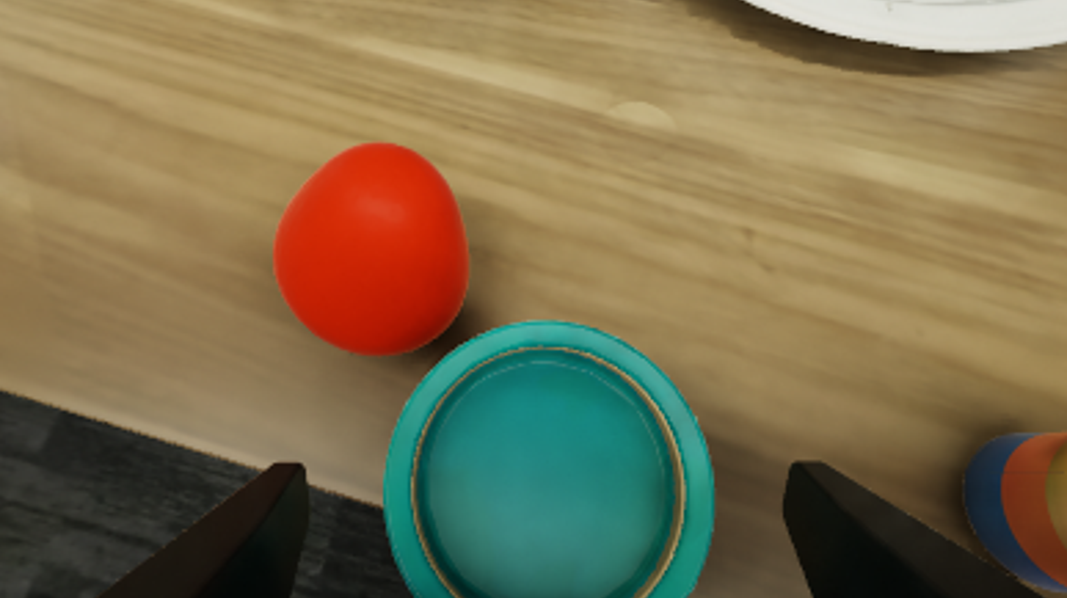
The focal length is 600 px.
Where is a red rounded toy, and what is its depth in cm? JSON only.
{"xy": [390, 290], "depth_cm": 12.0}
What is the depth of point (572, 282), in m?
0.161
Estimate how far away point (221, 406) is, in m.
0.149
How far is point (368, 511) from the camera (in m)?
1.117
